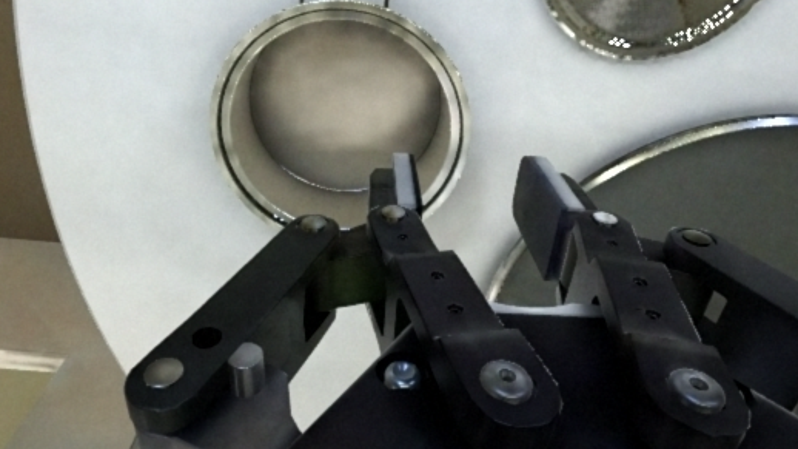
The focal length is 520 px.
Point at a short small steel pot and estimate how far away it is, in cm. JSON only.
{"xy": [364, 104], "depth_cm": 23.2}
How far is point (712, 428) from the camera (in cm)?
6.4
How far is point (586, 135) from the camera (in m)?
0.238
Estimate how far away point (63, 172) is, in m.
0.254
